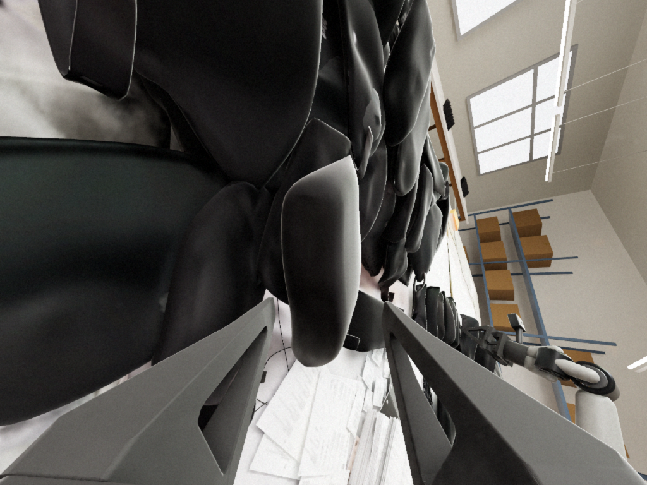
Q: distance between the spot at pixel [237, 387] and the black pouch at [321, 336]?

Around 2.1 inches

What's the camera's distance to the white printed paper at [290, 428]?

Around 8.3 inches

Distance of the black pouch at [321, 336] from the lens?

Around 4.9 inches

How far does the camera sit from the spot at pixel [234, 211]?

Around 4.8 inches

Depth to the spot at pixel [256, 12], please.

Around 4.9 inches

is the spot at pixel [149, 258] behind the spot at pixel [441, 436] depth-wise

Yes

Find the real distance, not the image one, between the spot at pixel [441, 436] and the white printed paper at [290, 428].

Around 7.9 inches

